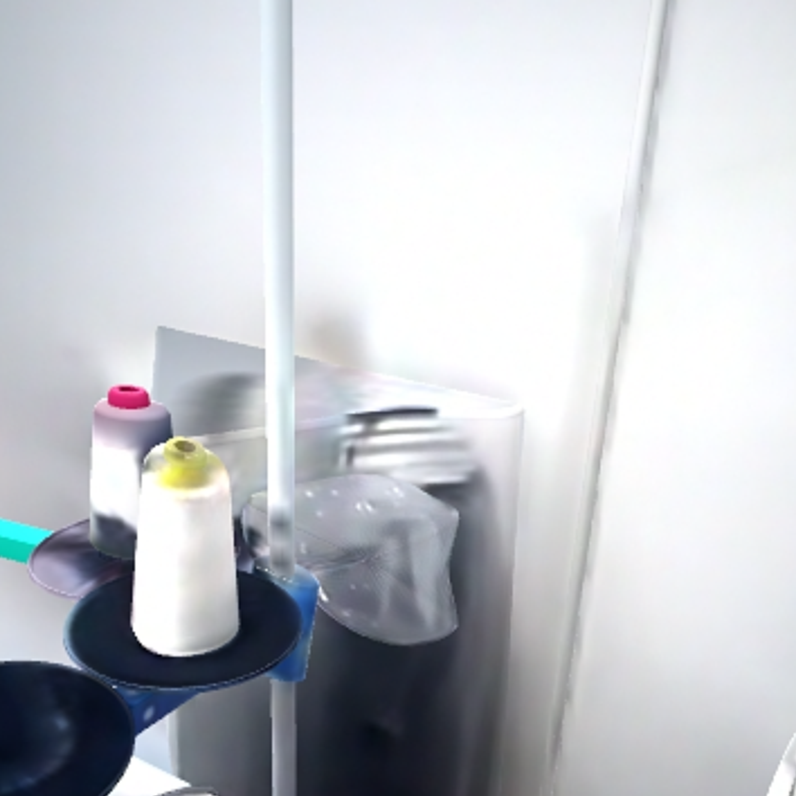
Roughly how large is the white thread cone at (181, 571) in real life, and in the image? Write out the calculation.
Actual size ≈ 12.7 cm
Endpoints: (173, 438), (187, 654)
Size in pixels = √((187 − 173)² + (654 − 438)²) = 216 px
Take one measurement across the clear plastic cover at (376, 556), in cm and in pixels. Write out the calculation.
Actual size ≈ 14.6 cm
Endpoints: (376, 475), (376, 640)
Size in pixels = 640 − 475 = 165 px
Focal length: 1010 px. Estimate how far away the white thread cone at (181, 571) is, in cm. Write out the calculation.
Distance from the camera = focal length × actual size ÷ size in pixels = 1010 × 12.7 ÷ 216 = 59.4 cm
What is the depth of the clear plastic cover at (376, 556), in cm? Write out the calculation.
Distance from the camera = focal length × actual size ÷ size in pixels = 1010 × 14.6 ÷ 165 = 89.4 cm
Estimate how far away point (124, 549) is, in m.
0.722
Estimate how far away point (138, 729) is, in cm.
59.2
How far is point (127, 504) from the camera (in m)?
0.709
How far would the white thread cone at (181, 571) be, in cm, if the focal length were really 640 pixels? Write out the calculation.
Distance from the camera = focal length × actual size ÷ size in pixels = 640 × 12.7 ÷ 216 = 37.6 cm
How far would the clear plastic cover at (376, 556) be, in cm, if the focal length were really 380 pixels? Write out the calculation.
Distance from the camera = focal length × actual size ÷ size in pixels = 380 × 14.6 ÷ 165 = 33.6 cm
